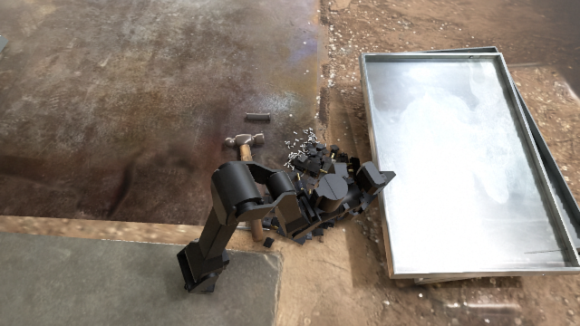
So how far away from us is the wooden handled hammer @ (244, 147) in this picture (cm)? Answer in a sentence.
It's about 97.1 centimetres away.

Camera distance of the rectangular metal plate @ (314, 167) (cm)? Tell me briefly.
Approximately 96.2 centimetres.

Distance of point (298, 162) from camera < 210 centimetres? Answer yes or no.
yes

